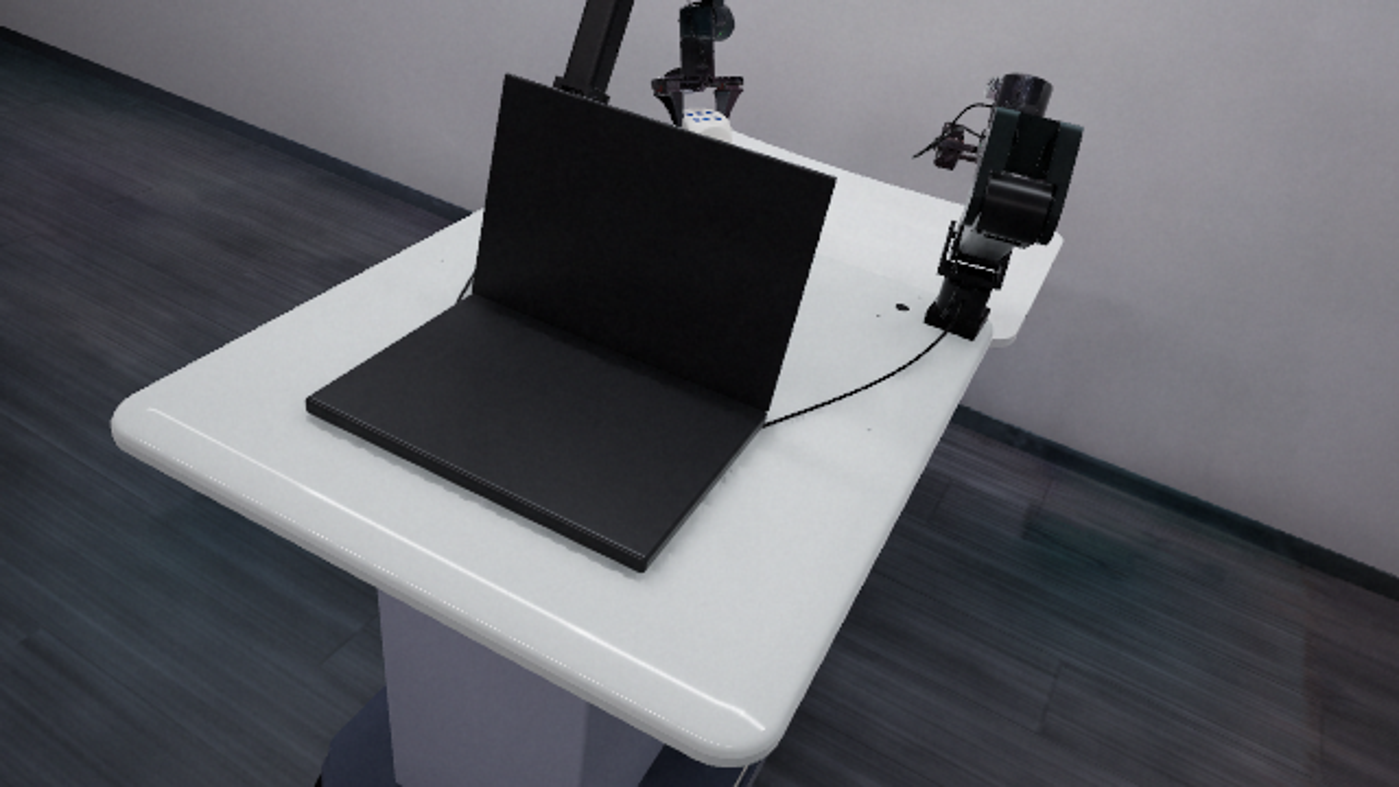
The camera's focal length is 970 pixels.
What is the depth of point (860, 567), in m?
0.88
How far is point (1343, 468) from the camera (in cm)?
198.2
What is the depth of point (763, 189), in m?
0.95
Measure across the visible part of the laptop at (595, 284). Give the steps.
Physical size ≈ 41.0 cm
Opposite edges: (491, 500), (673, 124)
Size in pixels = √((673 − 491)² + (500 − 124)²) = 418 px
